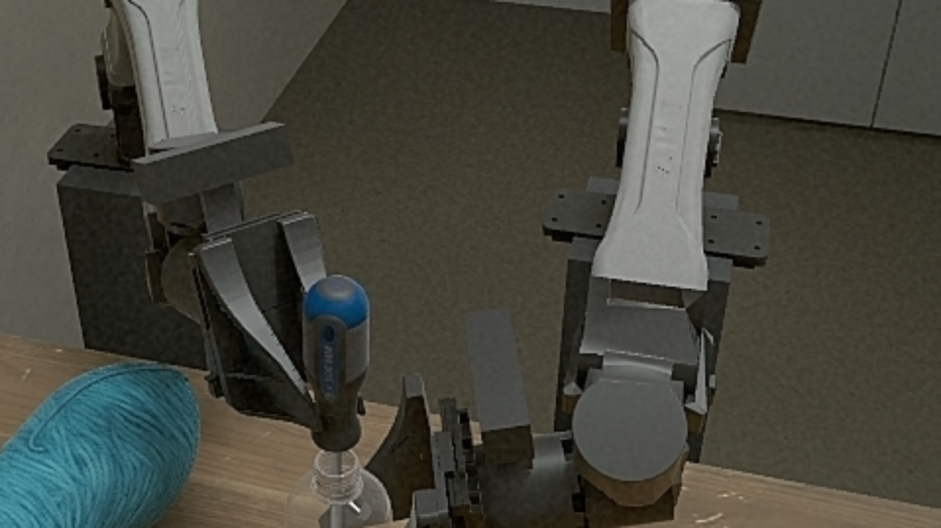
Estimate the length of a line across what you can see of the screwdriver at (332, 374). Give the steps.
Physical span ≈ 3.0 cm
Edges: (306, 374), (364, 374)
Span in pixels = 364 - 306 = 58 px
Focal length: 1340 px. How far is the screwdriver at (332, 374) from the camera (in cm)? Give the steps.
Distance from the camera = focal length × physical span / span in pixels = 1340 × 3.0 / 58 = 69.3 cm
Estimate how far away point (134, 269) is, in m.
1.346
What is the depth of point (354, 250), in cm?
270.5
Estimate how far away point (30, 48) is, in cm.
207.4
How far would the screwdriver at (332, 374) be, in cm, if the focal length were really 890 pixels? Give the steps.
Distance from the camera = focal length × physical span / span in pixels = 890 × 3.0 / 58 = 46.0 cm
